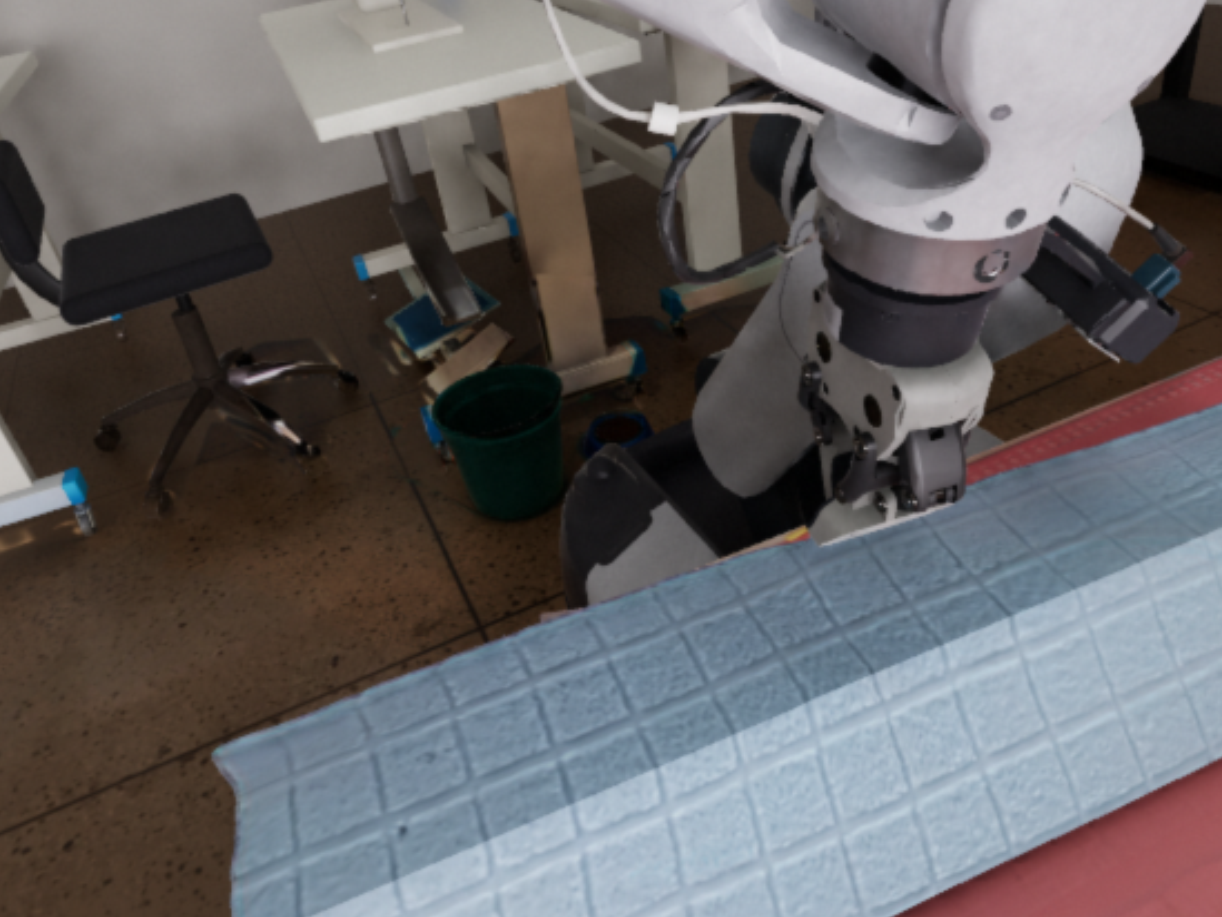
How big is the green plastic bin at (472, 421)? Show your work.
True span ≈ 29.1 cm
Edge pixels: (497, 367), (497, 515)
Apparent span = 515 − 367 = 148 px
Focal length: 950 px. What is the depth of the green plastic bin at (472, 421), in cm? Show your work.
Distance from the camera = focal length × true span / apparent span = 950 × 29.1 / 148 = 186.8 cm
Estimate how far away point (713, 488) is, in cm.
144.0
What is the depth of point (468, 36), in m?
1.82
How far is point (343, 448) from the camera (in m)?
2.10
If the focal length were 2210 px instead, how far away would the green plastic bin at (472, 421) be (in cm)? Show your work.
Distance from the camera = focal length × true span / apparent span = 2210 × 29.1 / 148 = 434.5 cm
